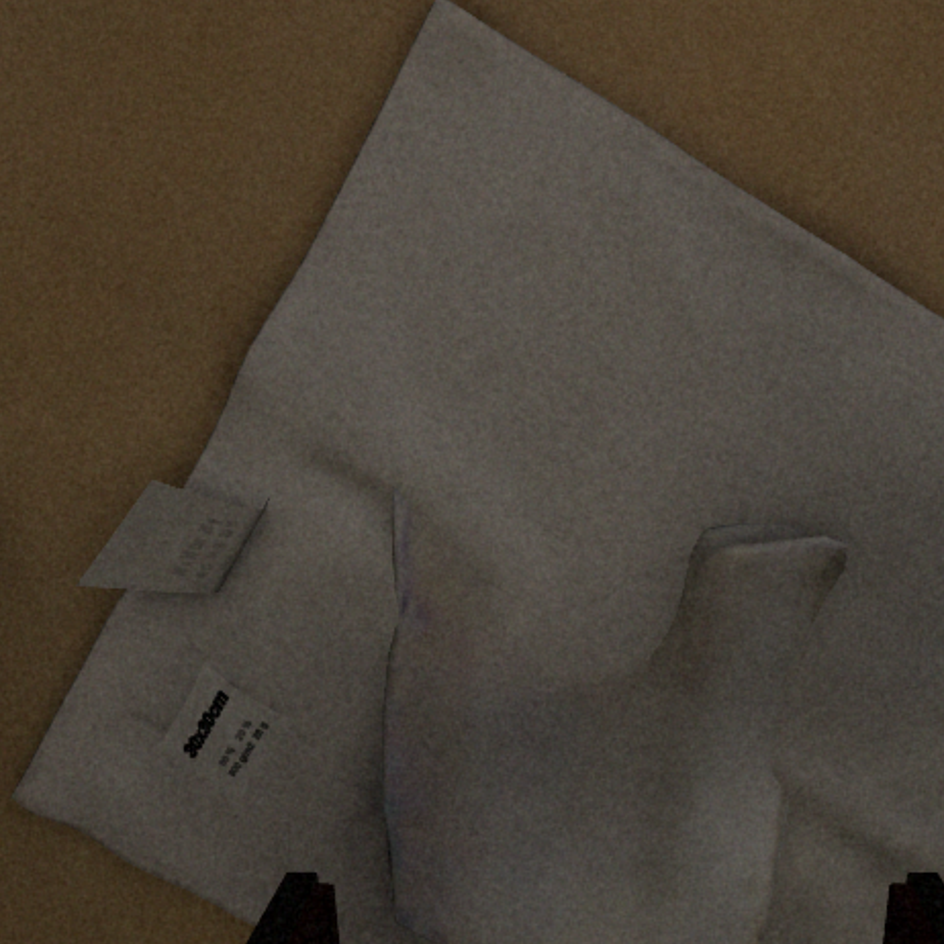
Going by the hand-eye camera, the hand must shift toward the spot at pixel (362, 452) up.
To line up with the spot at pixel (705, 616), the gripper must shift right.
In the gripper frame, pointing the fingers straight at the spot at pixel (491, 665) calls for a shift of 0.036 metres to the left and 0.031 metres down.
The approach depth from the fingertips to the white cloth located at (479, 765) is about 0.126 metres.
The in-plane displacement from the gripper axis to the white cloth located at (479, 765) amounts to 0.040 metres to the left and 0.063 metres down.
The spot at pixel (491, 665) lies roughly 0.141 metres from the fingertips.
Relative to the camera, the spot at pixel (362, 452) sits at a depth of 0.264 metres.
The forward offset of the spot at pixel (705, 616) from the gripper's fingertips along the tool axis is 0.125 metres.
